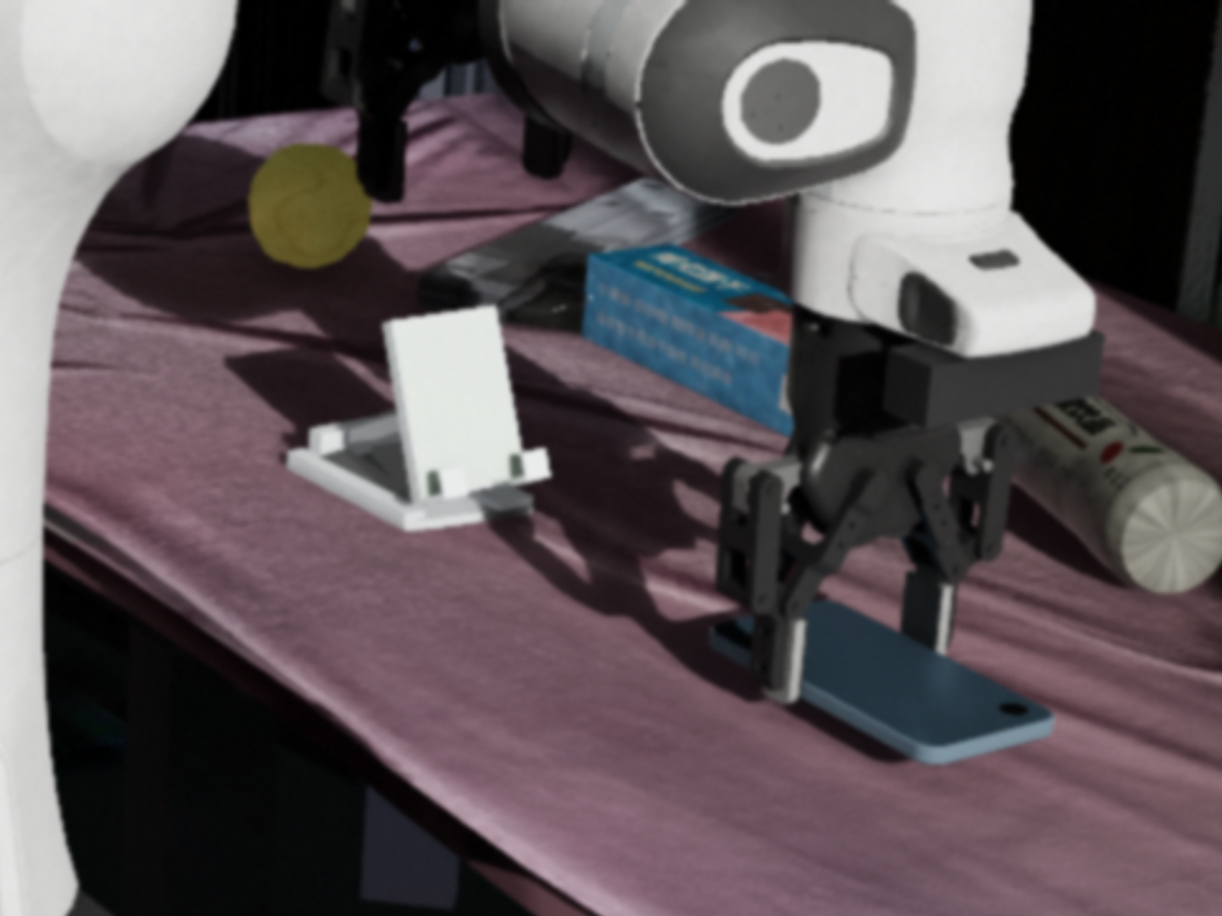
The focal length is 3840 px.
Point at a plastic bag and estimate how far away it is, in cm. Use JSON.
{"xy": [562, 307], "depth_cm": 204.0}
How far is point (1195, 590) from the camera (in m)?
1.760
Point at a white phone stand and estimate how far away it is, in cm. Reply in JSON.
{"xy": [433, 370], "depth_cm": 176.4}
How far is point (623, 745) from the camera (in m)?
1.551
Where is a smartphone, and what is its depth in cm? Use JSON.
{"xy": [851, 646], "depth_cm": 160.6}
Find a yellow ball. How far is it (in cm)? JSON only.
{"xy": [312, 203], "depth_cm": 210.2}
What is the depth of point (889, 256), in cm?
147.4
